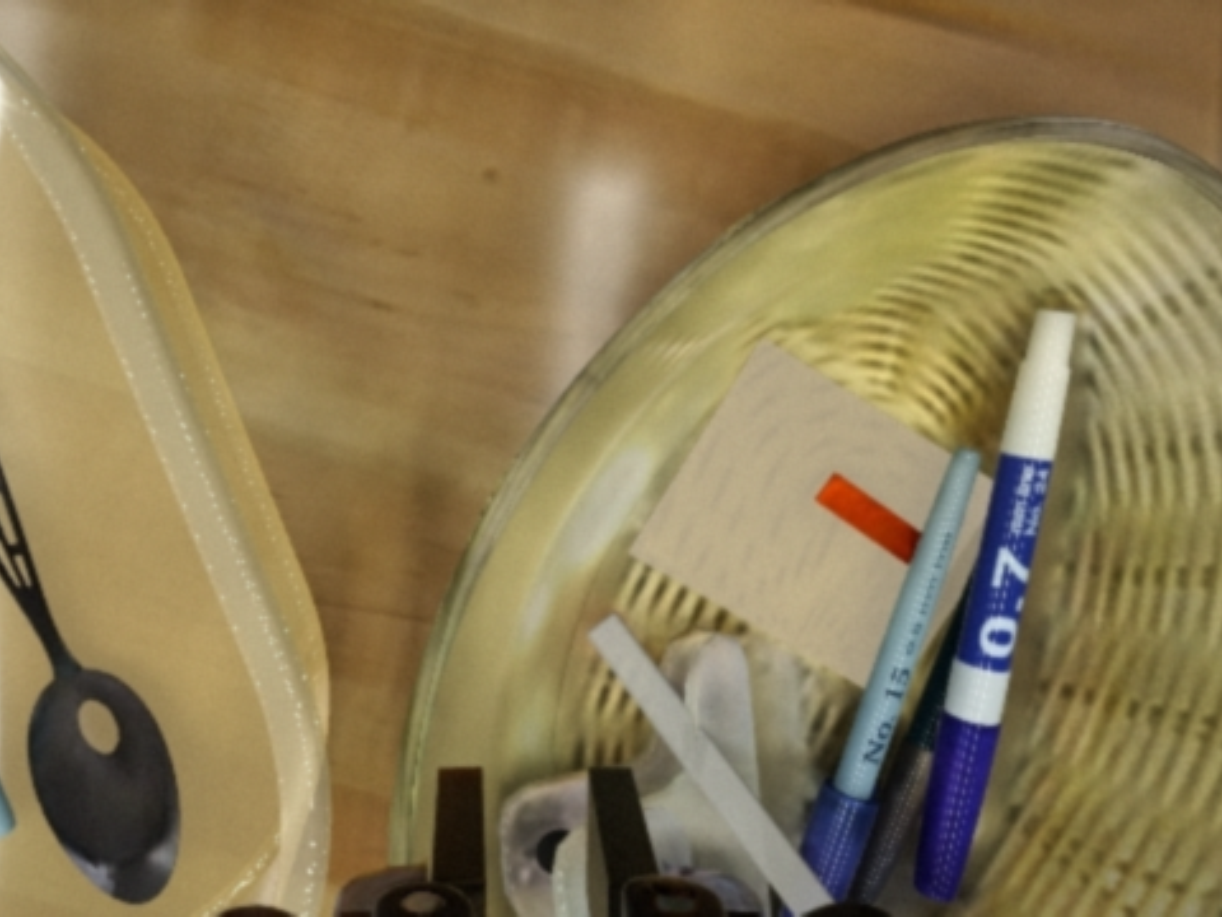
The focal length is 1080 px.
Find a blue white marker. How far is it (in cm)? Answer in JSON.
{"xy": [991, 604], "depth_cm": 23.9}
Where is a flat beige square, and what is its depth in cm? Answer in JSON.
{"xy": [785, 515], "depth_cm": 25.1}
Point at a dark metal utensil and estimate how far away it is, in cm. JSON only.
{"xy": [131, 803], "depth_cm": 26.6}
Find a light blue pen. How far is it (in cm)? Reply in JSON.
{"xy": [821, 844], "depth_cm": 25.2}
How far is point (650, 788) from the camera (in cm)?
24.9
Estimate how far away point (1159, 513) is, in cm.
23.2
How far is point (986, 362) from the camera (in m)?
0.250
